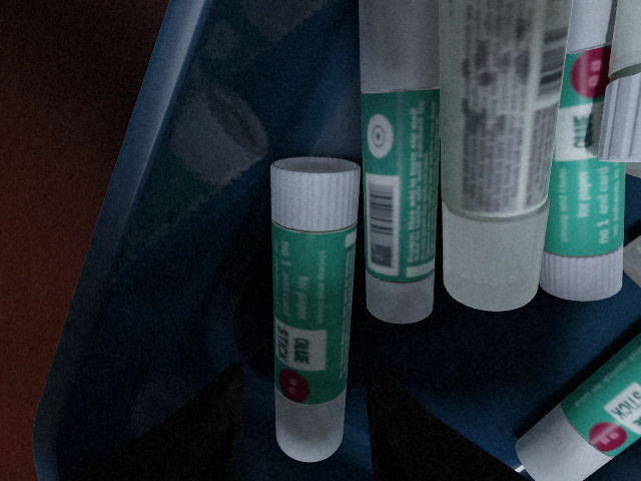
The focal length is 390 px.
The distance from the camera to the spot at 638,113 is 6.8 cm.
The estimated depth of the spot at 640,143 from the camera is 6.8 cm.
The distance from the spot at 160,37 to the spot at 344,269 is 6.8 cm.
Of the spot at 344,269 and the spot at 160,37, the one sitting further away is the spot at 344,269.
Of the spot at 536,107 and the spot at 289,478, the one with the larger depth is the spot at 289,478.
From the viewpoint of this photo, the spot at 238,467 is 12.3 cm away.
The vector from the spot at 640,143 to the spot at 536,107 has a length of 1.8 cm.
